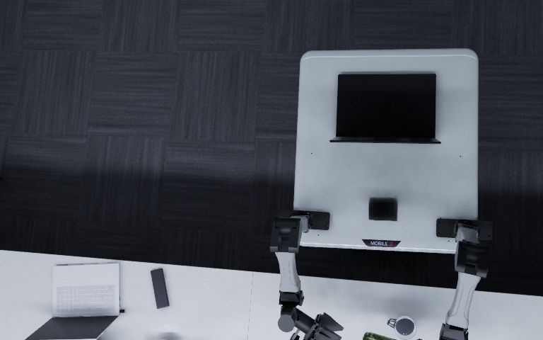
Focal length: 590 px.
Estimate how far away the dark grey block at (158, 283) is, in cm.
234.5
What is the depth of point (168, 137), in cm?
329.4
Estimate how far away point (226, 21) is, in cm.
332.2
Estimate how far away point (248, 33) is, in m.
3.286
